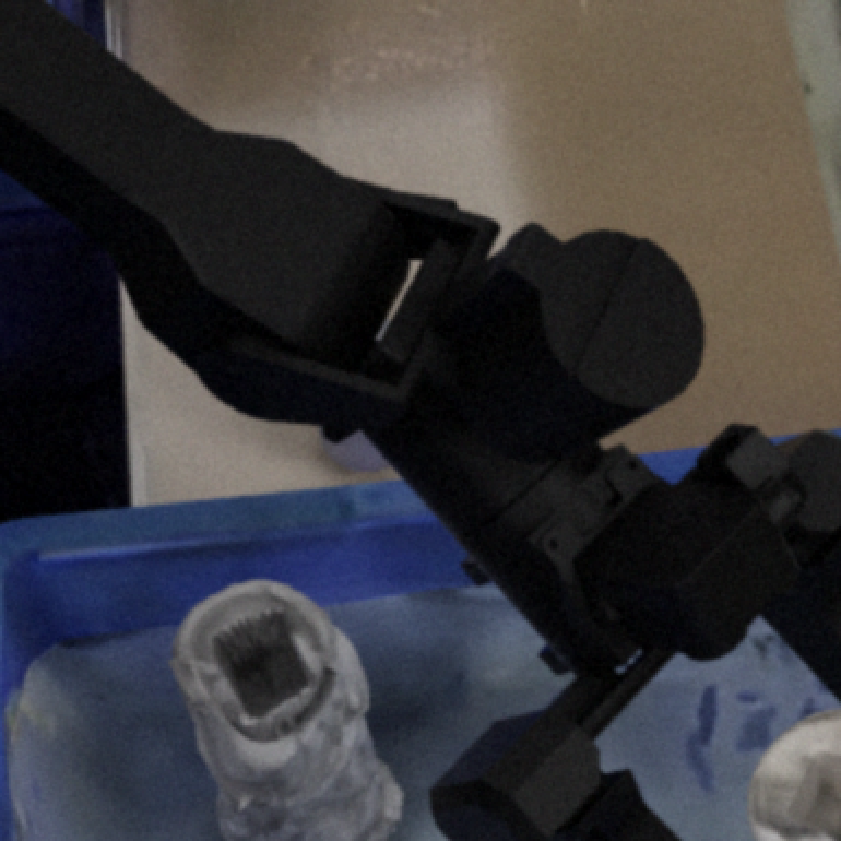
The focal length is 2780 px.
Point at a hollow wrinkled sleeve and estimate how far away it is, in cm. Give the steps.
Pixel: (280, 743)
Edges: (203, 755), (368, 706)
Size in pixels = √((368 − 203)² + (755 − 706)²) = 172 px
Physical size ≈ 5.9 cm
Depth = focal length × physical size ÷ size in pixels = 2780 × 5.9 ÷ 172 = 95.4 cm
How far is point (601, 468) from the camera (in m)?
0.905
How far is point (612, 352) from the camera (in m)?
0.829
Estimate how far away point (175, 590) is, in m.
1.047
